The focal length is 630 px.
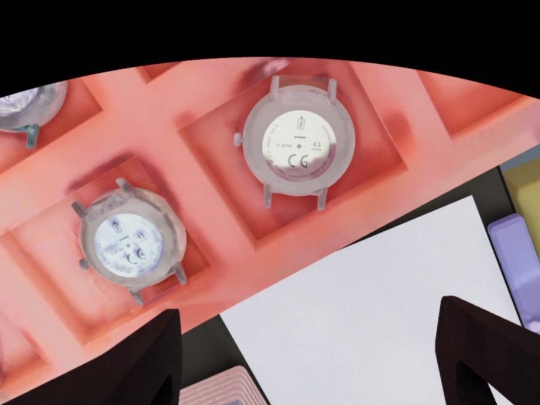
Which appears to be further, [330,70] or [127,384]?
[330,70]

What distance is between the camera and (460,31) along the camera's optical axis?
1.8 centimetres

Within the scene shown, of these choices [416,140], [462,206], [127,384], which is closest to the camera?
[127,384]

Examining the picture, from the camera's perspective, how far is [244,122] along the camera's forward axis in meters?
0.240

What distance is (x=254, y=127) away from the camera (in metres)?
0.231

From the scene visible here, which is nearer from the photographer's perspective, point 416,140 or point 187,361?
point 416,140

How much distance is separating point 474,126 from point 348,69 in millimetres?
52

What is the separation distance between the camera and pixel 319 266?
0.338m

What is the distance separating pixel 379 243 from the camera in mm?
333

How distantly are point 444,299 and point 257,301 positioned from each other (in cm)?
22.3

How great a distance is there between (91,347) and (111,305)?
1.9 cm

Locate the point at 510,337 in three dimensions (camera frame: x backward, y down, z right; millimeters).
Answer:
(-99, 21, 38)

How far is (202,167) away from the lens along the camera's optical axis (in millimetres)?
238

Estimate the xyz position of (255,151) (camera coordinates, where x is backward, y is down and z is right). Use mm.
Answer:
(-233, -19, -5)

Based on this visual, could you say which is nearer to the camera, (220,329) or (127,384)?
(127,384)

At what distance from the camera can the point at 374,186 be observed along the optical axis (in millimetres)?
238

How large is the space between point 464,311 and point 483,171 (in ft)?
0.420

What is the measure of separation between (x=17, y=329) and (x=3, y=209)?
61mm

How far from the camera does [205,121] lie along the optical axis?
24.0 centimetres

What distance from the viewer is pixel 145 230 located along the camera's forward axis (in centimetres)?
24.4

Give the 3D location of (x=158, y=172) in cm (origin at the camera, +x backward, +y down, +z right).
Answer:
(-23.5, -1.1, -4.2)

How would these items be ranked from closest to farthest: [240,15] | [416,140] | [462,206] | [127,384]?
[240,15]
[127,384]
[416,140]
[462,206]
